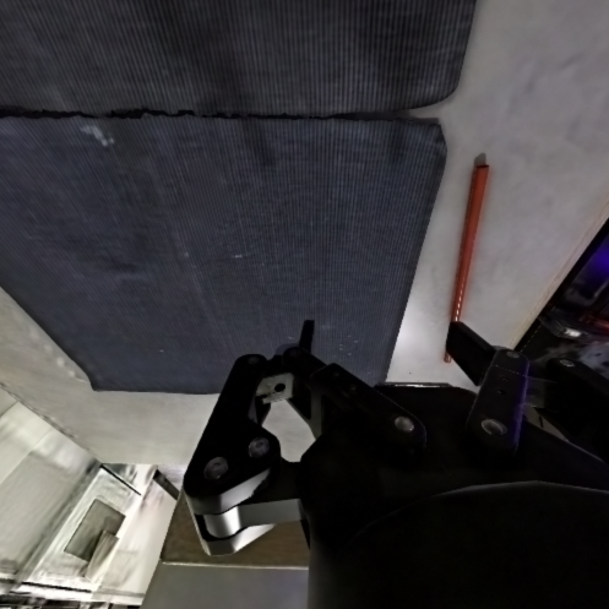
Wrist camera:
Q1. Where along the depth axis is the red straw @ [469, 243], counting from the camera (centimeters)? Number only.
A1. 19.2

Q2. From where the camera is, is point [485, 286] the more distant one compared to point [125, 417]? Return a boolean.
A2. False

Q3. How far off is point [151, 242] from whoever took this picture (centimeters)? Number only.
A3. 22.9

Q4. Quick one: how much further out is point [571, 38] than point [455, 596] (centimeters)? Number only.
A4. 9.4

